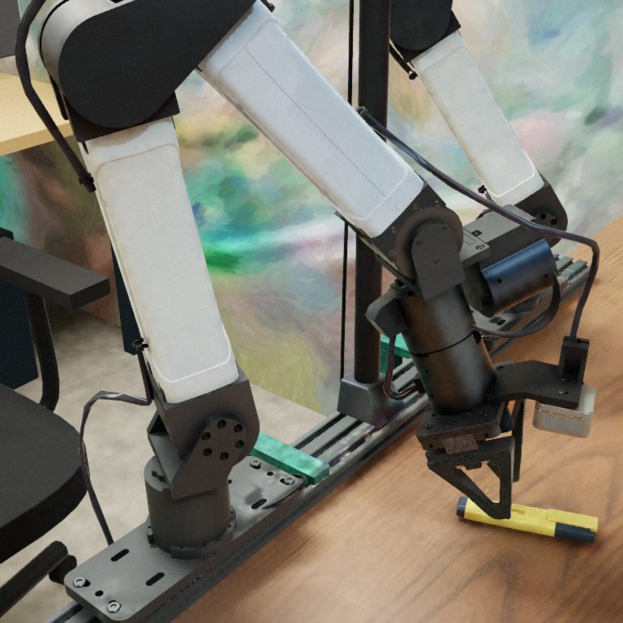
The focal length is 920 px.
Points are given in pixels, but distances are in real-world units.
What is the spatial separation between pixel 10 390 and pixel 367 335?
0.822 metres

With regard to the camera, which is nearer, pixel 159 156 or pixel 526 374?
pixel 159 156

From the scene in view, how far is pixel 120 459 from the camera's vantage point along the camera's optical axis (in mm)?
2102

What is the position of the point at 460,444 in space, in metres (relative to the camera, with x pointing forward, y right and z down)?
(0.698, 0.113, 0.102)

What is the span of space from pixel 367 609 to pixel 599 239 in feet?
2.609

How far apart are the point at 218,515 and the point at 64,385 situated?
179.8 cm

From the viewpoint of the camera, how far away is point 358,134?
601 mm

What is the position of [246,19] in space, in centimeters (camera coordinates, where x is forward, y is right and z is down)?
(53.4, -3.8, -17.0)

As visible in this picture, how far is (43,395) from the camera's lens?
4.928ft

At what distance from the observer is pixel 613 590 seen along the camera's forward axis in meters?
0.712

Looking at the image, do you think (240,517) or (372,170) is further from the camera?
(240,517)

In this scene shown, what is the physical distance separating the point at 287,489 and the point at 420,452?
0.563 feet

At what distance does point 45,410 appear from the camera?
1.419 metres

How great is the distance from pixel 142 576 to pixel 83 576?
4.4cm

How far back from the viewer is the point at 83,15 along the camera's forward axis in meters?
0.507

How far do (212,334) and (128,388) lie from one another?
5.917 feet

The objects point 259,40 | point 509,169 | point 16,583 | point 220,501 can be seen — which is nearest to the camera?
point 259,40

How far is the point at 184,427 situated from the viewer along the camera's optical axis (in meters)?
0.635

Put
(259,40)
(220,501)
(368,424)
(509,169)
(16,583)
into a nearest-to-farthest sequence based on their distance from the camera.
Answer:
(259,40), (220,501), (368,424), (509,169), (16,583)

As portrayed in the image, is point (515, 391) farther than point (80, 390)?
No

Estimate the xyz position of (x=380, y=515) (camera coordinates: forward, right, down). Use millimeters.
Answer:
(795, 60, 177)

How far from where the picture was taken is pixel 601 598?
70.6cm

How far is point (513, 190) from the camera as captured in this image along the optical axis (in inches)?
38.03
